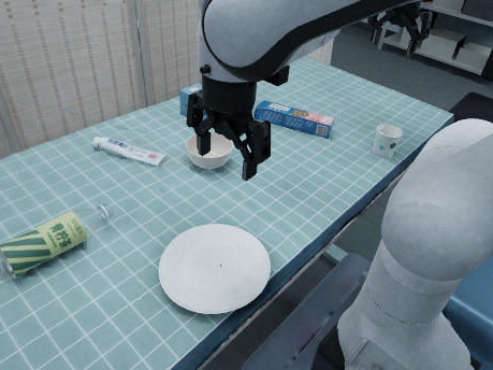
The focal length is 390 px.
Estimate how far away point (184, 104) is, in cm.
115.9
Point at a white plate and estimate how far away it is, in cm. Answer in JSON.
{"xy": [207, 273], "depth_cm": 72.9}
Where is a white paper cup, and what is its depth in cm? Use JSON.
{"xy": [387, 141], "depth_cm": 106.5}
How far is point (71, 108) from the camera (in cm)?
131.1
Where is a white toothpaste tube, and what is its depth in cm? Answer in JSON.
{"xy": [134, 152], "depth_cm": 99.4}
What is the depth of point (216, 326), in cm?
65.3
